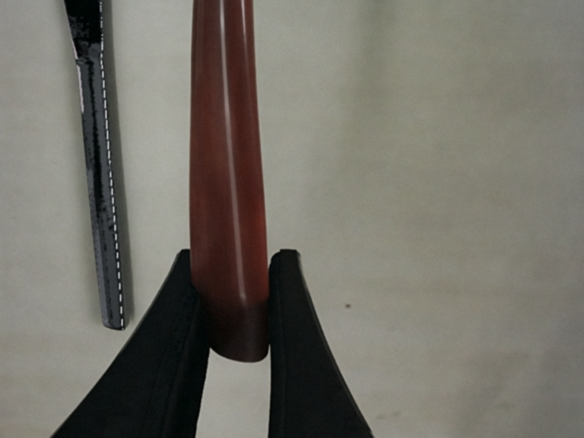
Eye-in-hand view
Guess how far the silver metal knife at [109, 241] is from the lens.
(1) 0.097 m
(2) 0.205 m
2

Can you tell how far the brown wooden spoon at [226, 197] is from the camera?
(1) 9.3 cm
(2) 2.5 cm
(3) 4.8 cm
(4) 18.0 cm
1

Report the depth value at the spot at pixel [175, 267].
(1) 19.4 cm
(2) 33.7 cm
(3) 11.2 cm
3

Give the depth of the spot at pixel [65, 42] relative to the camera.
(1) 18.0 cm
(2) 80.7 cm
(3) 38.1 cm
1

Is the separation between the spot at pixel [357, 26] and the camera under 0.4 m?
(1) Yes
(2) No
1

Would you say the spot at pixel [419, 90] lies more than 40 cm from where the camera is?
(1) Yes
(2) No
2

